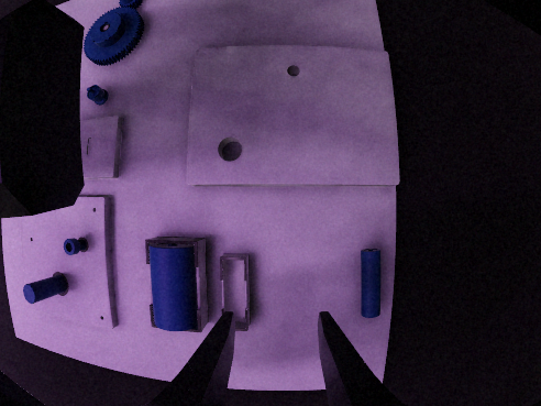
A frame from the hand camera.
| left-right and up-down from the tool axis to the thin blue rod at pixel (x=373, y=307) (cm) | 6.8 to the right and 4.8 down |
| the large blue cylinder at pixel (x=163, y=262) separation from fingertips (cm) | 8.8 |
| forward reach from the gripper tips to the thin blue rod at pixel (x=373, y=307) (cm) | 4.5 |
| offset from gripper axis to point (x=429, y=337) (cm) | 13.1 to the right and 9.5 down |
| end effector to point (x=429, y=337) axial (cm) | 4.2 |
